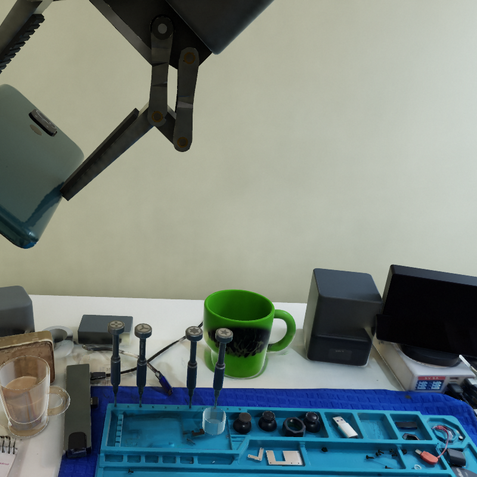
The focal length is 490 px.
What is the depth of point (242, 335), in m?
0.64
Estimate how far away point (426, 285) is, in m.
0.63
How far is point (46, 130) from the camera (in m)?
0.34
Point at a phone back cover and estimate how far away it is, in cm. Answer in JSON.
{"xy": [22, 203], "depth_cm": 24.0}
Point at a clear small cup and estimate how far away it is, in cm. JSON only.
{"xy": [213, 423], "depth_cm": 58.9}
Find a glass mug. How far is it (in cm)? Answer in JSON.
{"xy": [17, 396], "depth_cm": 53.4}
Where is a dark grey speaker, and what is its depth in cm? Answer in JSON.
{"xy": [341, 325], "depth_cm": 68.3}
